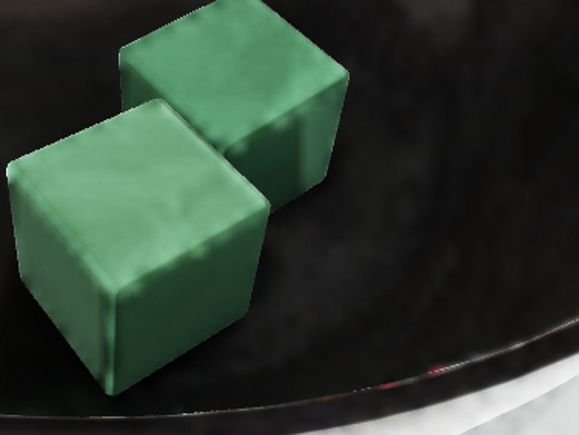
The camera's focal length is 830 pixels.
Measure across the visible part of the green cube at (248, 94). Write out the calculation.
Real span ≈ 3.4 cm
Opposite edges: (156, 30), (330, 152)
Apparent span = √((330 - 156)² + (152 - 30)²) = 213 px
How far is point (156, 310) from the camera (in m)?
0.105
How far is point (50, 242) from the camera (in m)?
0.105
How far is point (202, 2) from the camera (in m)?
0.170
